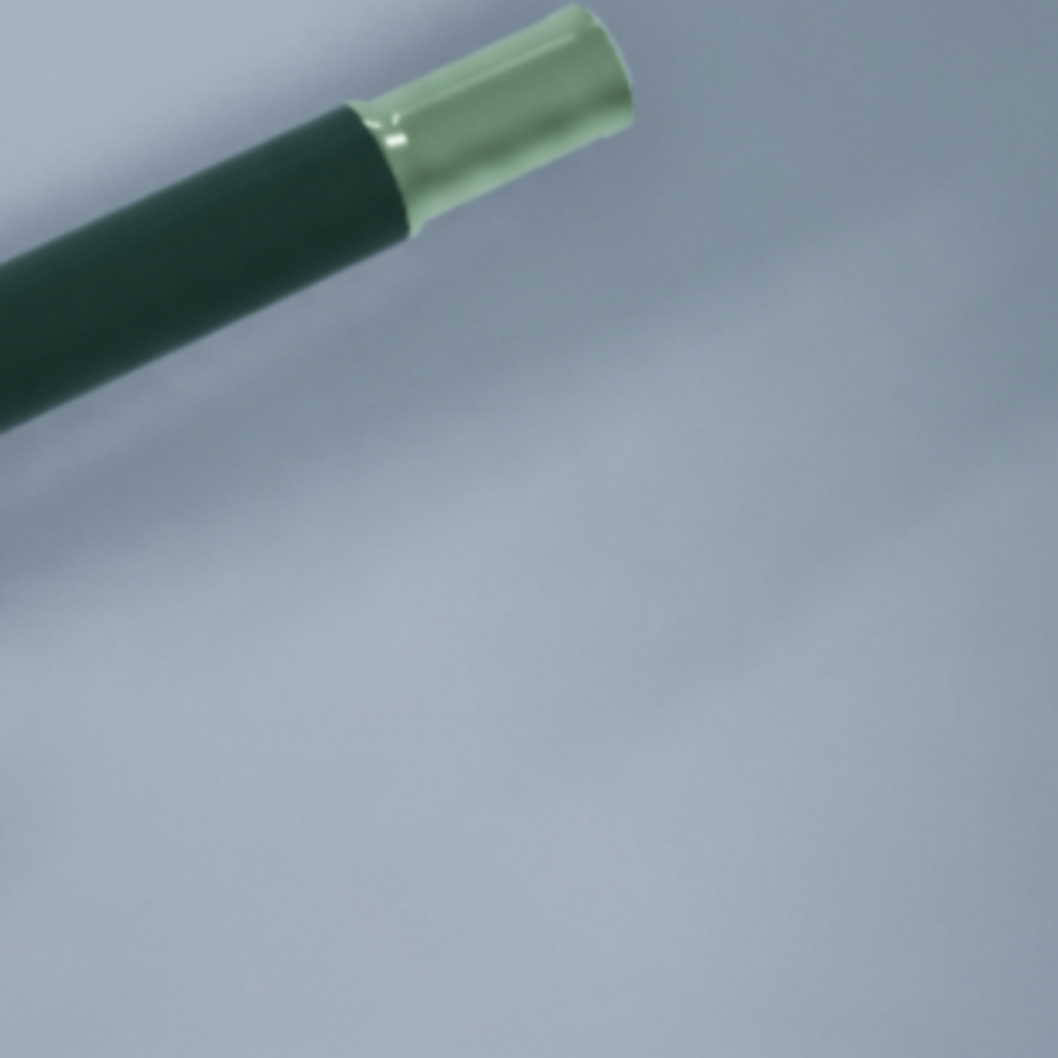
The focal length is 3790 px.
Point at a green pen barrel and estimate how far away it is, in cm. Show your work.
Pixel: (324, 219)
Endpoints: (47, 240), (115, 382)
Size in the image = √((115 − 47)² + (382 − 240)²) = 157 px
Actual size ≈ 1.1 cm
Depth = focal length × actual size / size in the image = 3790 × 1.1 / 157 = 26.6 cm
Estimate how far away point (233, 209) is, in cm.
26.4
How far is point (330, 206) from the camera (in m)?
0.265
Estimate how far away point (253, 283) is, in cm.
26.5
